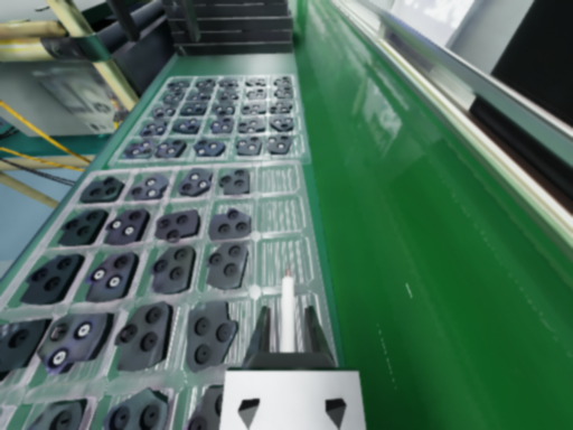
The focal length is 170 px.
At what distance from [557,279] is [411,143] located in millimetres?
233

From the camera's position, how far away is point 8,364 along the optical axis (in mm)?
135

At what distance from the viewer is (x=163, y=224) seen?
0.673ft

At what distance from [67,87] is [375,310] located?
71.9 centimetres

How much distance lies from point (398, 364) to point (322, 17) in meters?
1.164

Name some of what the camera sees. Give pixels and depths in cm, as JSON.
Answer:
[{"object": "black block", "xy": [283, 127], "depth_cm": 30.9}]

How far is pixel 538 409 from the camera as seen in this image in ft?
0.430

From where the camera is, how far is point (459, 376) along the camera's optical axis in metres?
0.141

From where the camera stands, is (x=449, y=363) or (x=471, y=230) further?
(x=471, y=230)

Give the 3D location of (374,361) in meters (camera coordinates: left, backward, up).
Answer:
(-0.074, -0.146, -0.123)

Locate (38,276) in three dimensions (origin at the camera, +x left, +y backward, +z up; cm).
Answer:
(25.0, -17.4, -6.1)

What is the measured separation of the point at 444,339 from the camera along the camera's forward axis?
0.504 feet

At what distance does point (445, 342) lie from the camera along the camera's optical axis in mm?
153

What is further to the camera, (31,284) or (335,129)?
(335,129)

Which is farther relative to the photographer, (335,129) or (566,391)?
(335,129)

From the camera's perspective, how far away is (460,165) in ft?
0.886

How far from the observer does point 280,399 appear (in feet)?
0.110

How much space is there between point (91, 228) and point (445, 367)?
1.234ft
